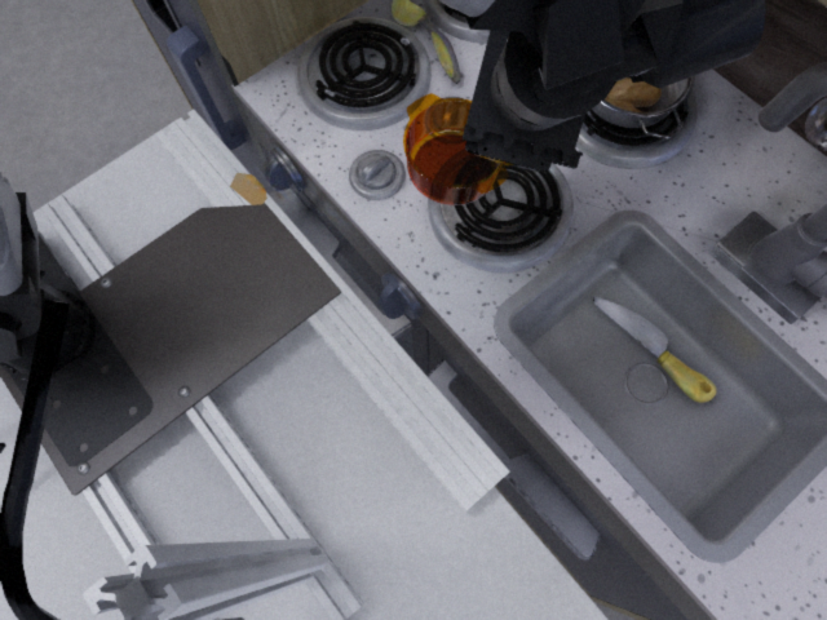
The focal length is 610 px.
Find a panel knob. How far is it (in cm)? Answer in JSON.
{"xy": [396, 305], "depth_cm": 59.4}
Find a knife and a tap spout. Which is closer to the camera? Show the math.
Knife: at (655, 336), depth ≈ 58.4 cm
Tap spout: at (794, 103), depth ≈ 41.7 cm
Comparison: 41.7 < 58.4
Answer: tap spout
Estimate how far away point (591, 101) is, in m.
0.30
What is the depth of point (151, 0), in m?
0.70
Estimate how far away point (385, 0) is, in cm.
65.7
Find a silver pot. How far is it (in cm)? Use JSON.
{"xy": [680, 88], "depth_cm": 56.8}
